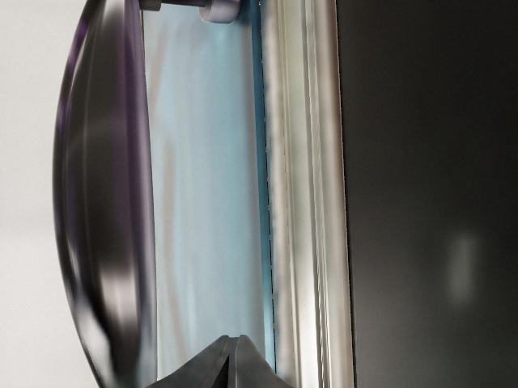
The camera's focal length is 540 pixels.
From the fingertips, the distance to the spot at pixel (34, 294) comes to 0.24 metres.
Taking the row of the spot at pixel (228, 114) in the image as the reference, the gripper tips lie below it.
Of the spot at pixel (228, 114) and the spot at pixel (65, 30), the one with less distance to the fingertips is the spot at pixel (228, 114).
